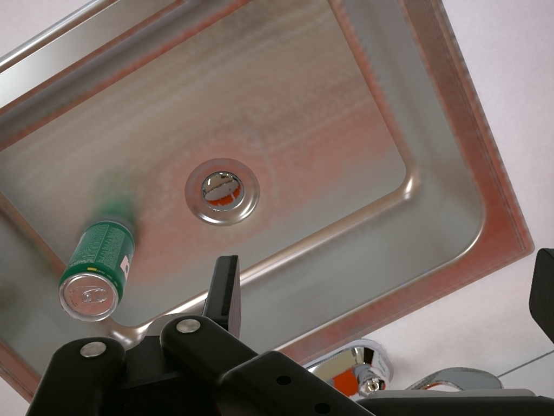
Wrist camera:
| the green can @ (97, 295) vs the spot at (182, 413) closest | the spot at (182, 413) |
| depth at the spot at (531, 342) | 54.2 centimetres |
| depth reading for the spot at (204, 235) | 57.7 centimetres |
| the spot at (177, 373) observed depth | 10.9 centimetres |
